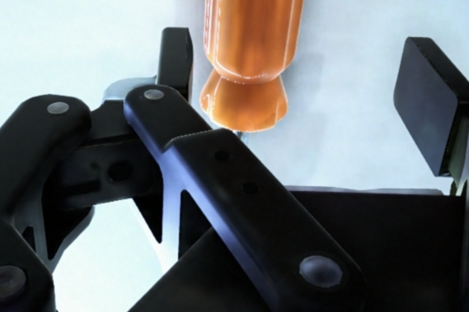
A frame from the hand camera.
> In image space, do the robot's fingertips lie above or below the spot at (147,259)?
Above
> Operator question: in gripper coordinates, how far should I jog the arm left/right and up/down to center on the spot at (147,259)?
0.052 metres left, 0.129 metres down
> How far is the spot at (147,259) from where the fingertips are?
0.149 metres
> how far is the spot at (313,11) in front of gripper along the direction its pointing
0.035 metres
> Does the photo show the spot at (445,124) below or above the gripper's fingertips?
Below
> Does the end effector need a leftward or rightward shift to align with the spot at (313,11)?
Right
